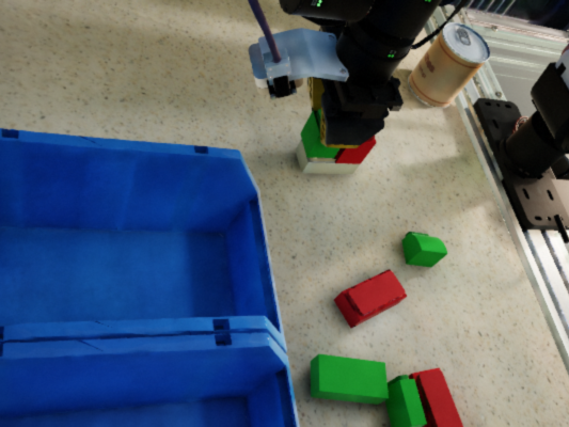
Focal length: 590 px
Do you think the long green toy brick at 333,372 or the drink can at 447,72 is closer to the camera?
The long green toy brick
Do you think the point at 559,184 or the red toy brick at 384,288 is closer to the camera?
The red toy brick at 384,288
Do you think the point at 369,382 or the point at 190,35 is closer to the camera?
The point at 369,382
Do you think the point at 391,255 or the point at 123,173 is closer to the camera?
The point at 123,173
